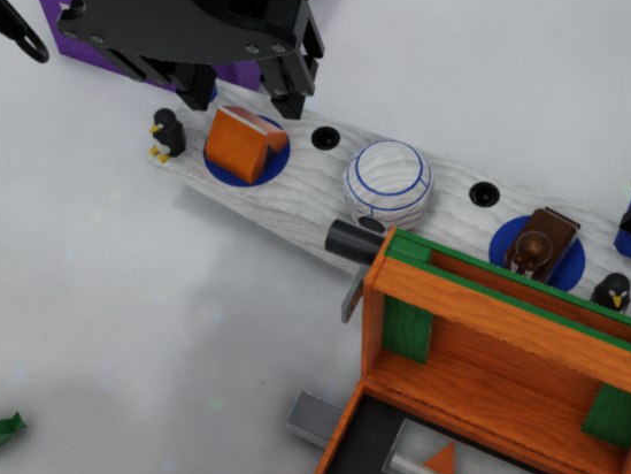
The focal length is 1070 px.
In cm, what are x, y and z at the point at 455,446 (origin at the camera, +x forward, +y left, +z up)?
(47.7, -6.2, -9.2)

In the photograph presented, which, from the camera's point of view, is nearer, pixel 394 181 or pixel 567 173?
pixel 394 181

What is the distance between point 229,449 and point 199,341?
5.6cm

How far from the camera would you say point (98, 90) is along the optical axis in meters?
0.587

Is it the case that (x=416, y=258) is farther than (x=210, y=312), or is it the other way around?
(x=210, y=312)

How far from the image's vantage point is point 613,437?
45.1cm

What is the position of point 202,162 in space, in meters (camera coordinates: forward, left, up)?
(0.510, 0.054, 0.035)

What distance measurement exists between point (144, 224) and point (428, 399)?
17.4 centimetres

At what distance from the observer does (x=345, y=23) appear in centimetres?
60.3

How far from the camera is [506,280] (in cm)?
40.4

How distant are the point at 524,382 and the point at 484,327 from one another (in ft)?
0.281

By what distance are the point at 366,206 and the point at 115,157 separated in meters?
0.161

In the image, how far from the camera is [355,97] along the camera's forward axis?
1.895 feet

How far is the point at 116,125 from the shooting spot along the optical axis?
575 millimetres

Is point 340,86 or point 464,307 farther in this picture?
point 340,86

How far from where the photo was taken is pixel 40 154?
22.36 inches

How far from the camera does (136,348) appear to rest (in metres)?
0.511
